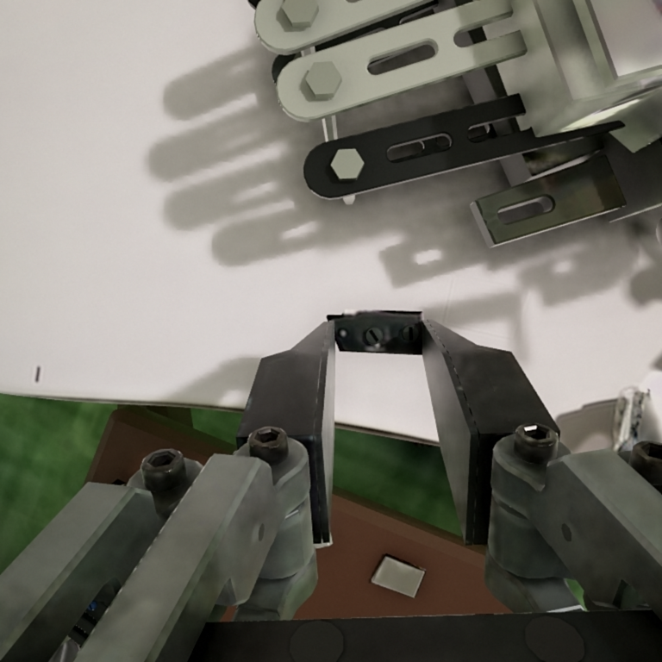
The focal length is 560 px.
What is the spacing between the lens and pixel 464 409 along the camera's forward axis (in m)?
0.085

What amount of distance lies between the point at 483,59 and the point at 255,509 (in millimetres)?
110

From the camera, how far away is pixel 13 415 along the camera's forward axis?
0.458 m

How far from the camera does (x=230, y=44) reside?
0.178 metres

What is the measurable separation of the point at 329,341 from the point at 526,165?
8.4 centimetres

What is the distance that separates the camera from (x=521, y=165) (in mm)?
159

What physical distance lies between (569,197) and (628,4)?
1.95 inches

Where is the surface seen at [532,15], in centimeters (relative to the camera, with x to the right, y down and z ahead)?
(4.2, -6.5, 11.6)

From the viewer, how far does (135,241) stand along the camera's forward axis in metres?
0.182

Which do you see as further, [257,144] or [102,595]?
[257,144]

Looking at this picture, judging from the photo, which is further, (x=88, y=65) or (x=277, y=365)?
(x=88, y=65)

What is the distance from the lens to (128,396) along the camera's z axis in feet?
0.602

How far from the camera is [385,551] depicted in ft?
0.931

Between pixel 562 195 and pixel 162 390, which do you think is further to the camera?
pixel 162 390

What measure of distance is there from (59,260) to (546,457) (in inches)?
6.55

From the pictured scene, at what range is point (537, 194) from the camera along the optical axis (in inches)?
5.75

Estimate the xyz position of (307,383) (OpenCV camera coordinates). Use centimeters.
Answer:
(-0.4, 0.9, 9.4)
